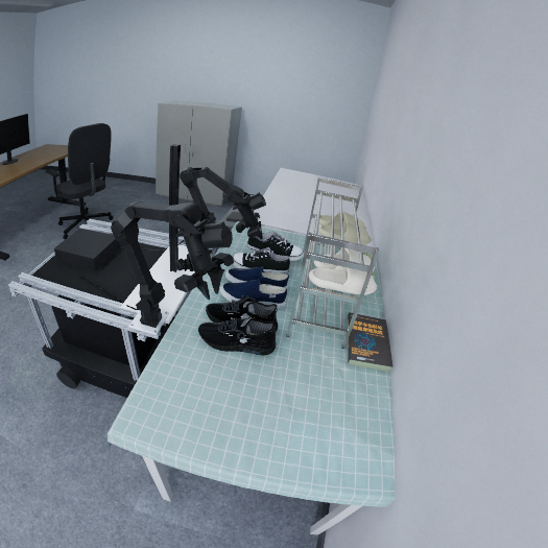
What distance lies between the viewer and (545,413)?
317 mm

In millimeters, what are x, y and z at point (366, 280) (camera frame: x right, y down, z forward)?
(288, 20, 973)

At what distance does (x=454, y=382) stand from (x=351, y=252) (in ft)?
2.068

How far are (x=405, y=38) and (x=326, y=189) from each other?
141.3 centimetres

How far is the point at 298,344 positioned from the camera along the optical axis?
3.688 feet

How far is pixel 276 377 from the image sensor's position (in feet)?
3.244

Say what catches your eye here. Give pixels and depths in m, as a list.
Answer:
- metal shoe rack (340, 244): 0.934 m
- black book (373, 341): 1.146 m

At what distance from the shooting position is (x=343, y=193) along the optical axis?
262.5 cm

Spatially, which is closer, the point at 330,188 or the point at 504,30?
the point at 504,30

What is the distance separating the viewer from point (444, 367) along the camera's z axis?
0.688m

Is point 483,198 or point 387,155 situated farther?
point 387,155

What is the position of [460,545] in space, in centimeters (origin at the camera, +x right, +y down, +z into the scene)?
(32.8, 47.5, 35.4)

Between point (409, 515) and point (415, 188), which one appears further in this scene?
point (415, 188)

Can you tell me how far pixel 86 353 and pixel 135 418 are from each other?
0.928 m

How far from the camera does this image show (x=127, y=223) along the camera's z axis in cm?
86.5

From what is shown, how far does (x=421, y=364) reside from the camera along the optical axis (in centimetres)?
82.8

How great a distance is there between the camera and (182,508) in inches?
45.20

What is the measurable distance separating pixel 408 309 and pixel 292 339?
425mm
